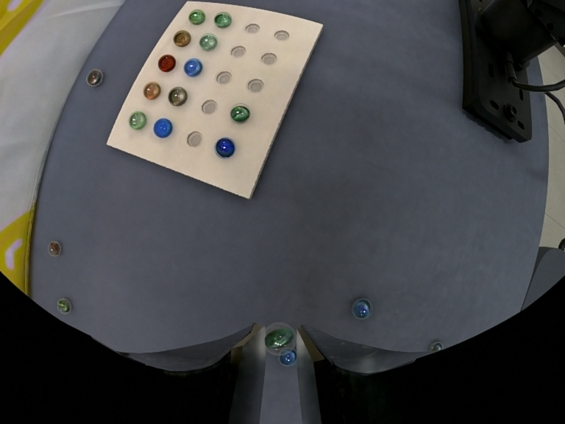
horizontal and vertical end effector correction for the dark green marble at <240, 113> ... 24 millimetres left, then 78 millimetres up
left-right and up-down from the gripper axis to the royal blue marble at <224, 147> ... 33 millimetres left, then 58 millimetres up
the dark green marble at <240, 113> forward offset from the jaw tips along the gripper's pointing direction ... 85 millimetres
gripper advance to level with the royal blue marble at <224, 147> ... 77 millimetres
